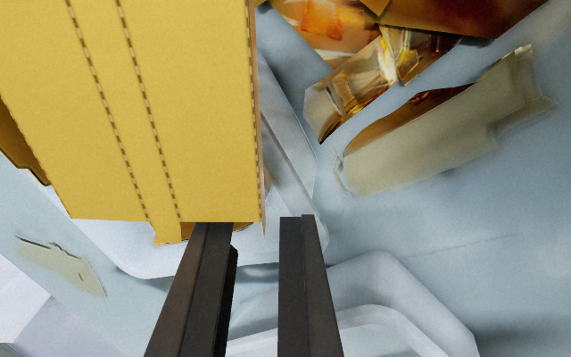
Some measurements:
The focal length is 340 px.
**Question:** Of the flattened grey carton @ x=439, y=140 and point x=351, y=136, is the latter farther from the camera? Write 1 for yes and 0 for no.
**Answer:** 1

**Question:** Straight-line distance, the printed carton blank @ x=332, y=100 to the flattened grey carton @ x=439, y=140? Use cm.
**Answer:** Somewhere around 8.5 cm.

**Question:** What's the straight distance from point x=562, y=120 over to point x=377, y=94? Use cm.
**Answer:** They're about 12.8 cm apart.

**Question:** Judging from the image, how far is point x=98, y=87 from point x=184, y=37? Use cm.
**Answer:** Somewhere around 2.6 cm.

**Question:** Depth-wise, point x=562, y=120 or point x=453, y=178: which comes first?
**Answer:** Point x=562, y=120 is nearer the lens.

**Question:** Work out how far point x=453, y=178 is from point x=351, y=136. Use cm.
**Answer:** Straight line: 9.4 cm.

